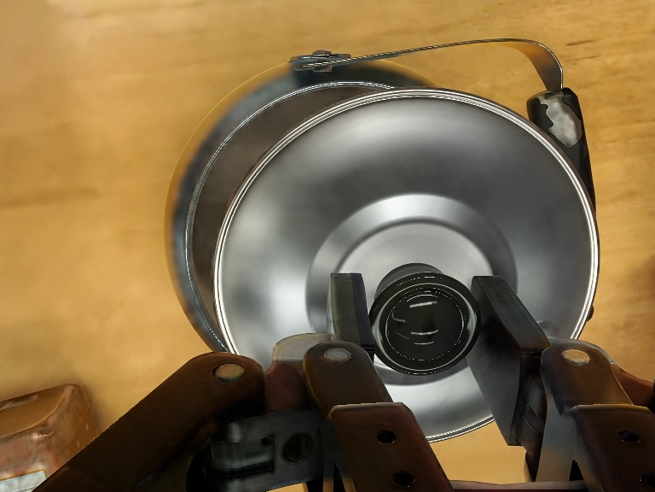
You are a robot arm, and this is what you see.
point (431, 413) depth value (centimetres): 19
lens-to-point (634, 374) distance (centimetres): 31
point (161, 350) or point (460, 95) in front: point (460, 95)
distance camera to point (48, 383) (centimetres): 29
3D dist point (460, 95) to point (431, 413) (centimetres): 8
